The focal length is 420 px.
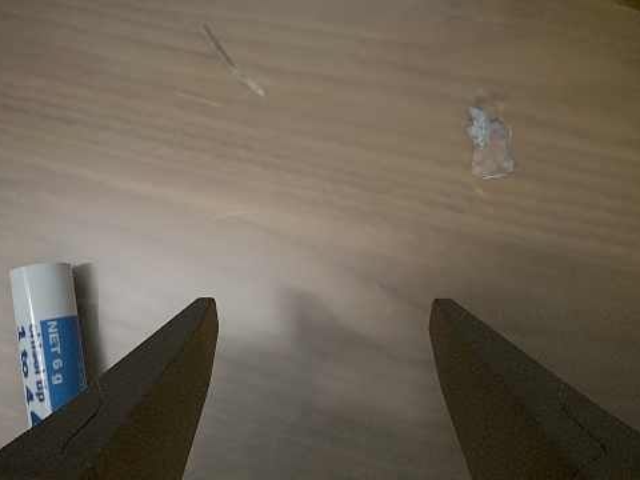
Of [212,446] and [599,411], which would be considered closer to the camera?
[599,411]

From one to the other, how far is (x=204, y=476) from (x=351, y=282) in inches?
3.28

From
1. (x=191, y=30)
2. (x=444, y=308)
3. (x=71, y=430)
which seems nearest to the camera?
(x=71, y=430)

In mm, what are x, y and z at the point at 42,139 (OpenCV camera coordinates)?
(-106, -38, 158)

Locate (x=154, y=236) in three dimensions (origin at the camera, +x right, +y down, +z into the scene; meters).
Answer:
(-0.061, -0.001, 0.153)

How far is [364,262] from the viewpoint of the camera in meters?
0.152

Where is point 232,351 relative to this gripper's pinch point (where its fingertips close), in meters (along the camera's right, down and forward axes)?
(-0.032, 0.020, 0.041)

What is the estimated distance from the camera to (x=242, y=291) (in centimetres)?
15.0

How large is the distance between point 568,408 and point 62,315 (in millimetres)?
141

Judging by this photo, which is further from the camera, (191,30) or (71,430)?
(191,30)

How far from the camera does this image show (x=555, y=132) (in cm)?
15.8

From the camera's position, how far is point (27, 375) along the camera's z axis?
129mm

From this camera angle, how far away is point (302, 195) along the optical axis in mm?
155

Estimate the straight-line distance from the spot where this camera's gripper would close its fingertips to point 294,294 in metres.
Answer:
0.045

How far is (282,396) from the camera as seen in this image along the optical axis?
14.5 cm

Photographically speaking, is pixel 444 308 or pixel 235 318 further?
pixel 235 318

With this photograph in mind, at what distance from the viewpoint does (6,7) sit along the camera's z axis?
0.541 feet

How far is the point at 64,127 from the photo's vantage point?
15.8cm

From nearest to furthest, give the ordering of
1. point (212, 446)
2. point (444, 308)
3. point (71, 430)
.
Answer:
point (71, 430) → point (444, 308) → point (212, 446)

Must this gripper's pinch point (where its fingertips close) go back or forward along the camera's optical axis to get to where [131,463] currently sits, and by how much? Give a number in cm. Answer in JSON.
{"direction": "back", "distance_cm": 4.2}

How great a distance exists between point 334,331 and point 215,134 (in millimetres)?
86

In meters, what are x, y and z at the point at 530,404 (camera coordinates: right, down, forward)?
(0.033, 0.026, 0.066)

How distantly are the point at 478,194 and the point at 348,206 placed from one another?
4.8 centimetres

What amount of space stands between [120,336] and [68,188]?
0.059 meters

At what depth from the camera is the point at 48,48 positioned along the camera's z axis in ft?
0.533

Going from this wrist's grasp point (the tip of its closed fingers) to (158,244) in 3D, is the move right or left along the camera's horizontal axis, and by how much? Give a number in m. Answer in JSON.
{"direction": "left", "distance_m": 0.060}

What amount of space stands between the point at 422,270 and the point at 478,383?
7.4cm
